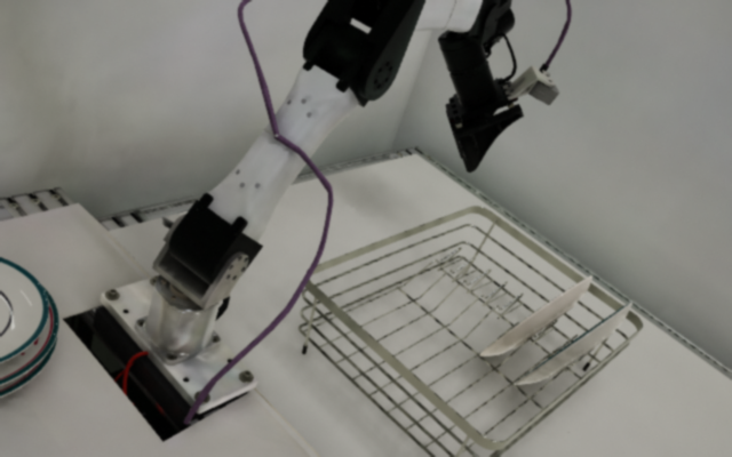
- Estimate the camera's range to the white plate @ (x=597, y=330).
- ~90.7 cm
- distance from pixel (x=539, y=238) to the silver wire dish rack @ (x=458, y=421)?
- ~70.9 cm
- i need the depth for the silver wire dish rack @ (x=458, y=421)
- ~79.4 cm
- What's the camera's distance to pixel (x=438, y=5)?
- ~90.0 cm
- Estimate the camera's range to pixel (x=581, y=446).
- ~98.6 cm
